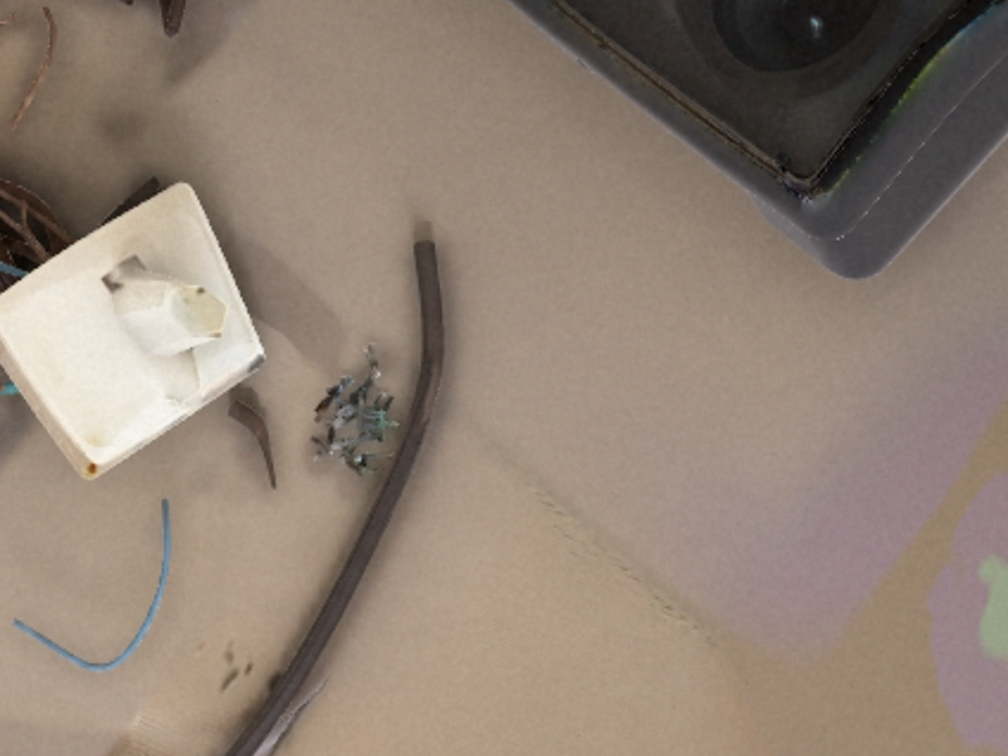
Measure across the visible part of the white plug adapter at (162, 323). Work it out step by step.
True span ≈ 3.3 cm
Opposite edges: (155, 354), (174, 278)
Span in pixels = √((174 − 155)² + (354 − 278)²) = 78 px
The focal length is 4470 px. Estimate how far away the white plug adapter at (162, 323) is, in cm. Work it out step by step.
Distance = focal length × true span / span in pixels = 4470 × 3.3 / 78 = 189.1 cm
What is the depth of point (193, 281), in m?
1.80
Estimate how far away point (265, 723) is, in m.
1.77
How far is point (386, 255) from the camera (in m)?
1.82
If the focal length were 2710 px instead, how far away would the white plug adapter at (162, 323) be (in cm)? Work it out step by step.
Distance = focal length × true span / span in pixels = 2710 × 3.3 / 78 = 114.7 cm
